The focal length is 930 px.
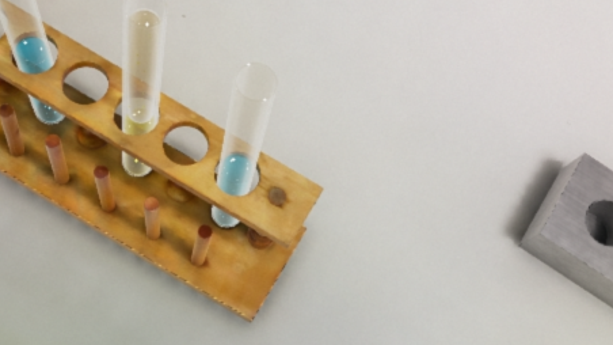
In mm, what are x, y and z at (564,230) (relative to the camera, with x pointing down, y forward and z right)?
(33, 535, 149)

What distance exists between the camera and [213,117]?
0.56 meters

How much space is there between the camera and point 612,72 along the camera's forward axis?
0.61 metres

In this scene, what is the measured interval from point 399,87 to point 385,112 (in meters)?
0.02

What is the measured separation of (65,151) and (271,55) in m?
0.14

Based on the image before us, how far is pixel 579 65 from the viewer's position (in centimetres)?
60.8

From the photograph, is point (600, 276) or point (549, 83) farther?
point (549, 83)

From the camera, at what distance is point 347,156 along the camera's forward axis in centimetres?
56.7

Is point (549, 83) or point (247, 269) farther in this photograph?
point (549, 83)

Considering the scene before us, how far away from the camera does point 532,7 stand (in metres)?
0.61

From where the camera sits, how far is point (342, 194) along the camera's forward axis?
1.835ft

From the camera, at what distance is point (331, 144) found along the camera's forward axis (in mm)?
567

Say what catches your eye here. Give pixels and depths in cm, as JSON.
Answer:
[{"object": "wooden test tube rack", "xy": [238, 276], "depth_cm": 52.3}]

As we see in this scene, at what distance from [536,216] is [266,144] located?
171 millimetres

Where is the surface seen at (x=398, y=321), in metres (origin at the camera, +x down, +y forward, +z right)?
(0.087, 0.542, 0.053)

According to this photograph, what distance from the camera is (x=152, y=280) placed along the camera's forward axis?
20.82 inches

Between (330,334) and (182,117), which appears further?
(330,334)

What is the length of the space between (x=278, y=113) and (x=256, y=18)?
0.06m
